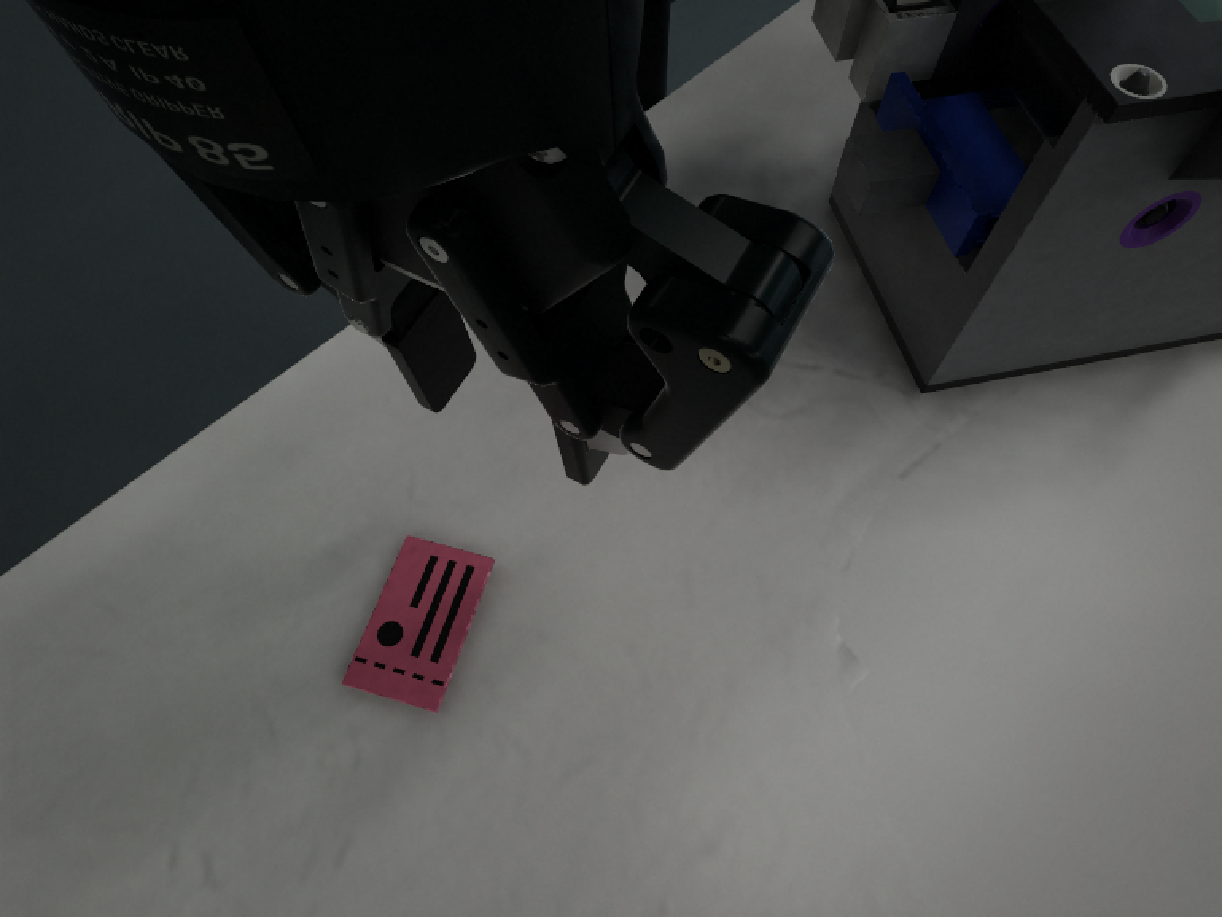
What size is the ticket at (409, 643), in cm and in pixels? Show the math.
Real span ≈ 5.6 cm
Endpoints: (389, 698), (447, 546)
Apparent span = √((447 − 389)² + (698 − 546)²) = 163 px
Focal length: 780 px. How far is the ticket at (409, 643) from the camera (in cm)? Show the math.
Distance from the camera = focal length × real span ÷ apparent span = 780 × 5.6 ÷ 163 = 26.8 cm
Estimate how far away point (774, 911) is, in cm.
23.3
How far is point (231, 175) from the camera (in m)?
0.092
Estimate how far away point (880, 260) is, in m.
0.332
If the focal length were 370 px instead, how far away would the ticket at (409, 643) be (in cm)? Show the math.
Distance from the camera = focal length × real span ÷ apparent span = 370 × 5.6 ÷ 163 = 12.7 cm
